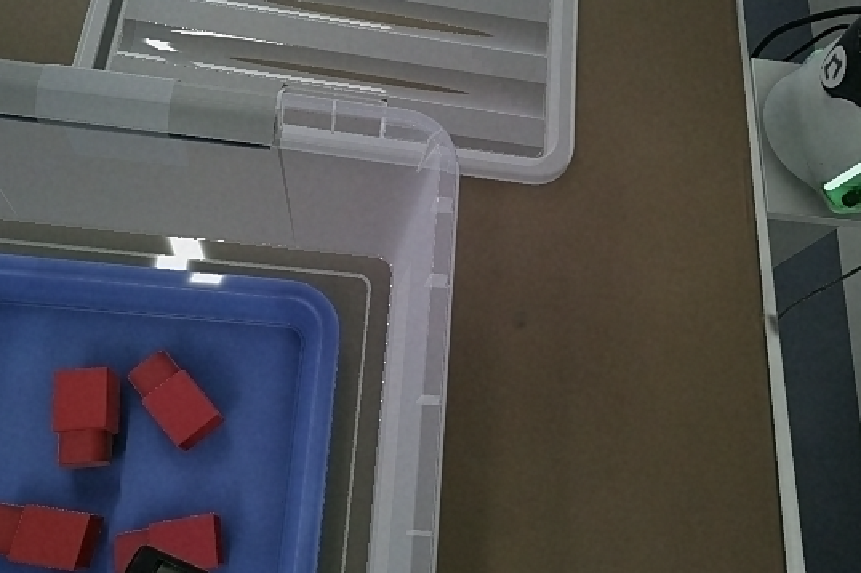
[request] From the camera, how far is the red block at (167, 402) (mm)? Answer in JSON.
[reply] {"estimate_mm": 491}
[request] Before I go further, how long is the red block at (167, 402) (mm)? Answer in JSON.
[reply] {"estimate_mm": 64}
